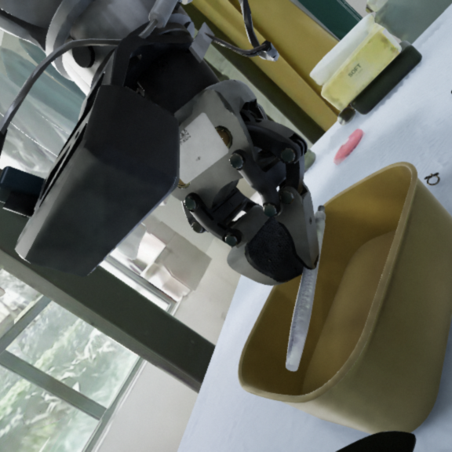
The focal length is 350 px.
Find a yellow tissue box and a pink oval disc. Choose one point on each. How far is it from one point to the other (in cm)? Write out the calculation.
Yellow tissue box: pixel (344, 82), depth ≈ 54.7 cm
Pink oval disc: pixel (360, 134), depth ≈ 51.2 cm
Gap across the image ≈ 9.2 cm
Depth gap = 54.7 - 51.2 = 3.5 cm
Total distance = √(gap across the image² + depth gap²) = √(9.2² + 3.5²) = 9.8 cm
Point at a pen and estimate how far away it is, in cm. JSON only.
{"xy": [303, 315], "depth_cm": 19.0}
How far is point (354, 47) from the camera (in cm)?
54.3
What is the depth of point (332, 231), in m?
0.307
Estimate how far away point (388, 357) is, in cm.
15.9
